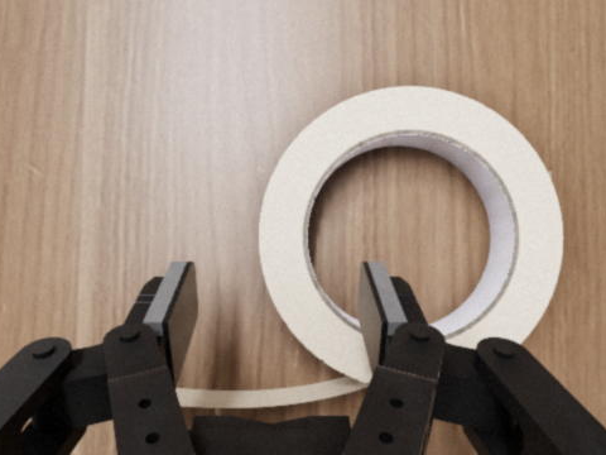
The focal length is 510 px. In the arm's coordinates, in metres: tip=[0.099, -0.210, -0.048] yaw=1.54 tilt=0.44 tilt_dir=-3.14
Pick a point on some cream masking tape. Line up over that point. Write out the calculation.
Cream masking tape: at (529, 254)
Spot straight below the gripper: (279, 283)
Gap right in the picture ≈ 0.096 m
Gap up in the picture ≈ 0.012 m
Picture right, in the arm's axes = (cos(yaw), sin(yaw)) = (cos(1.54), sin(1.54)) = (0.031, 1.000)
Picture up, in the arm's axes = (-sin(yaw), cos(yaw)) = (-1.000, 0.031)
Move = gap right × picture right + gap up × picture up = 0.096 × (0.031, 1.000) + 0.012 × (-1.000, 0.031) = (-0.009, 0.096) m
New position = tip + move = (0.099, -0.210) + (-0.009, 0.096) = (0.090, -0.114) m
Distance to move = √((-0.009)² + 0.096²) = 0.096 m
Lined up before the move (within 0.02 m)? 0.096 ≥ 0.02, so no
